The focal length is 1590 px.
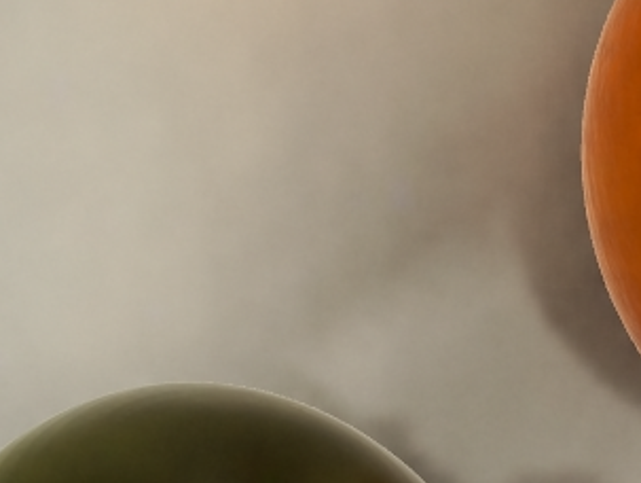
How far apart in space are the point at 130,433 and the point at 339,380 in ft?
0.223

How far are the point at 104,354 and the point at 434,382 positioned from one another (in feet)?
0.146

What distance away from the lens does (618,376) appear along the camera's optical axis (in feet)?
0.713

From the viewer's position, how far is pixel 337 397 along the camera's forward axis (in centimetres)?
21.5

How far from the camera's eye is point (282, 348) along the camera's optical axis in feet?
0.700

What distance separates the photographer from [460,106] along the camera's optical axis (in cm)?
21.0

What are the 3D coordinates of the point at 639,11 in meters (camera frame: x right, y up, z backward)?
(0.033, 0.024, -0.165)

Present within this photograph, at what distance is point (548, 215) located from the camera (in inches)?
8.39

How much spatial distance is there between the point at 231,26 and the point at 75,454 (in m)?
0.076

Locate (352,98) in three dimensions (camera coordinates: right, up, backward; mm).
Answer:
(4, 19, -209)

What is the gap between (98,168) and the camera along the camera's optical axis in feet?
0.682

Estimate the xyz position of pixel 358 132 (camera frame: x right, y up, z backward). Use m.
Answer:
(0.005, 0.014, -0.209)

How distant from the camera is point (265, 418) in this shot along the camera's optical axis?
0.511 feet

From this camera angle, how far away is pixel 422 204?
212 millimetres

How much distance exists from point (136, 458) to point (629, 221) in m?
0.056

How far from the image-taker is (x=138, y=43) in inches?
8.09
